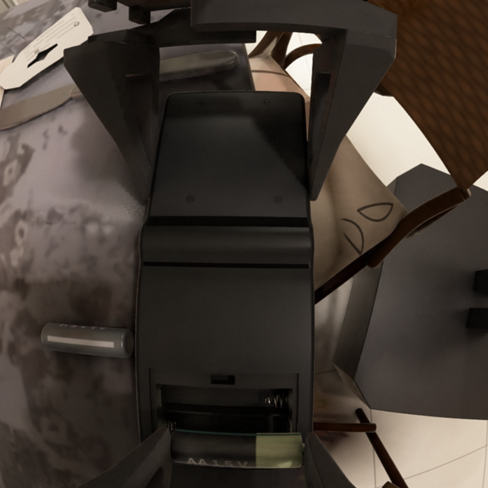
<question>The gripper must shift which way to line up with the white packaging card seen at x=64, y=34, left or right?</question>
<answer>left</answer>
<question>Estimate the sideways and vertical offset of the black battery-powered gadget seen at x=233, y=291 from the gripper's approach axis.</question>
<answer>You'd move 0.2 centimetres left and 4.4 centimetres up.</answer>
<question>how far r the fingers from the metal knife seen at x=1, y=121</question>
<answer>approx 24.4 centimetres</answer>
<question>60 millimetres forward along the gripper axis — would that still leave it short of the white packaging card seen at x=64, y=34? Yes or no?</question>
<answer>yes</answer>
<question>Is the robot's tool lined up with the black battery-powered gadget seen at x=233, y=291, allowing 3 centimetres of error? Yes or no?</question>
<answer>no</answer>
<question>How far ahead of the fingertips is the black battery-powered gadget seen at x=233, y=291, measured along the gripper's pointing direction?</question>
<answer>Looks like 4.0 centimetres.</answer>
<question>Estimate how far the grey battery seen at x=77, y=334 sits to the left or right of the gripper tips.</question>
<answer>About 8.0 centimetres left.</answer>
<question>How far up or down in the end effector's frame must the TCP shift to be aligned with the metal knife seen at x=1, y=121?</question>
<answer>It's 13.8 centimetres up.</answer>
